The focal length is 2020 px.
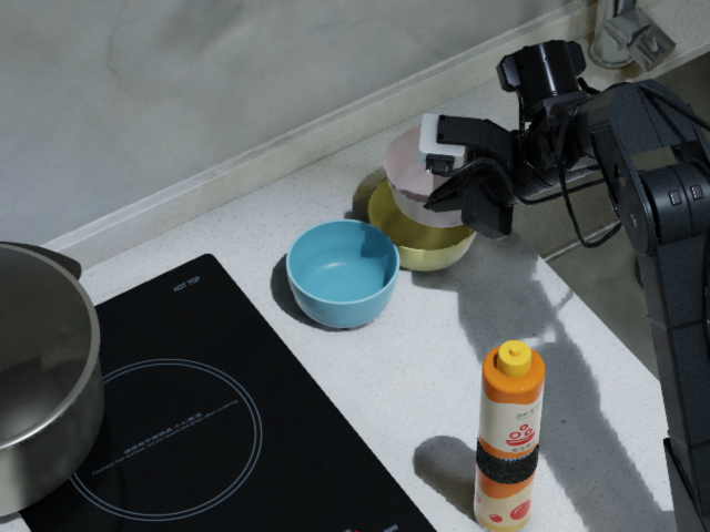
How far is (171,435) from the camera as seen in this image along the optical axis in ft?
6.273

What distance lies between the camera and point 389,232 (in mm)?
2082

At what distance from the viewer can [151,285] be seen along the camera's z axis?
203.7cm

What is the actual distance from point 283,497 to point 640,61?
0.657m

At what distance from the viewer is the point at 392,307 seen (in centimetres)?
201.9

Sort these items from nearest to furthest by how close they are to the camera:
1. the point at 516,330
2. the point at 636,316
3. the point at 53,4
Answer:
the point at 53,4
the point at 516,330
the point at 636,316

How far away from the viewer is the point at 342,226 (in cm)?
202.6

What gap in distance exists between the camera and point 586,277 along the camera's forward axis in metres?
2.316

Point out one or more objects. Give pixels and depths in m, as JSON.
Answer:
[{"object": "blue bowl", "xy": [346, 273], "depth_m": 2.044}, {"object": "cooking pot", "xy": [72, 439], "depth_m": 1.816}, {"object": "faucet", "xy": [656, 49], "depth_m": 2.157}]

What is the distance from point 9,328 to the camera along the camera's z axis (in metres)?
1.801

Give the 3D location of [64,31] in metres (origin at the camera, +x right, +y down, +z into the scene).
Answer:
(-0.266, -0.215, 1.845)

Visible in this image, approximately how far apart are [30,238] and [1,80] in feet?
0.704

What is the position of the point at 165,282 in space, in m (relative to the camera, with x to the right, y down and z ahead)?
(-0.191, 0.016, 2.039)

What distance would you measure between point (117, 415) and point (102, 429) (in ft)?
0.069

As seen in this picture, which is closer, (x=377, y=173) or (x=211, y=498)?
(x=211, y=498)

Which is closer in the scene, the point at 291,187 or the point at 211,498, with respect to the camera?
the point at 211,498

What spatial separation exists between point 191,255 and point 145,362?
149 millimetres

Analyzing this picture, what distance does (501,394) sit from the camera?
168.2 centimetres
